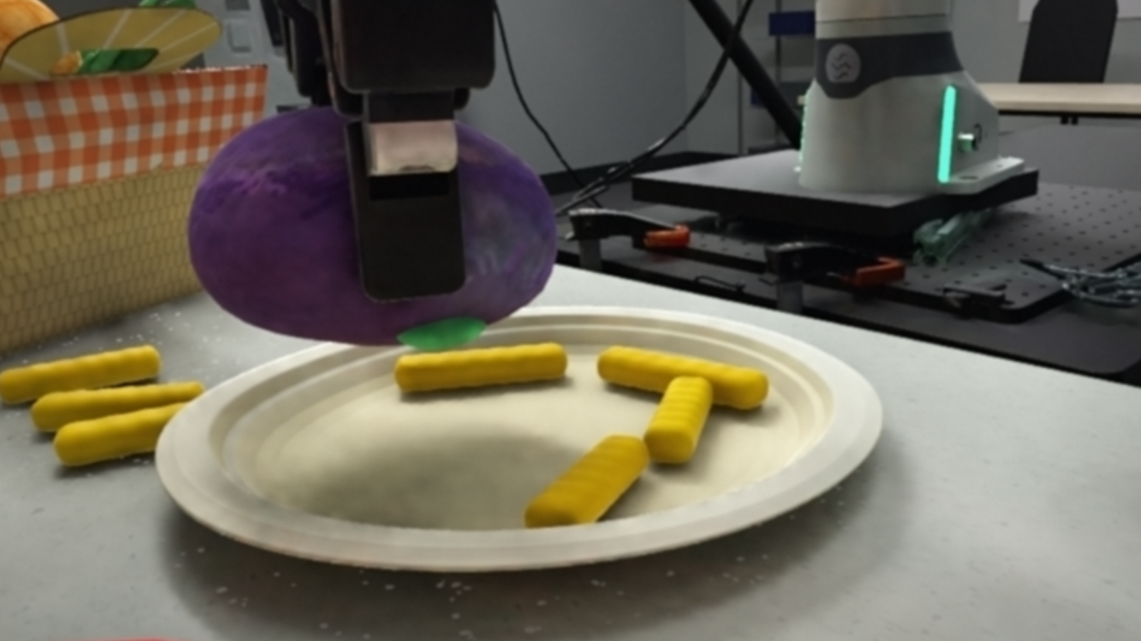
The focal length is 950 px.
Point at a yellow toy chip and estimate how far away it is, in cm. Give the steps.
Pixel: (617, 474)
Opposite edges: (569, 468), (606, 510)
Size in pixels = sqrt((606 - 569)^2 + (510 - 468)^2) = 56 px
Real size ≈ 1.3 cm
Distance = focal length * real size / size in pixels = 950 * 1.3 / 56 = 22.1 cm
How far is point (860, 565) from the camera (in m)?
0.189
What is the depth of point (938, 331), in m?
0.617
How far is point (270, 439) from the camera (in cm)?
24.7
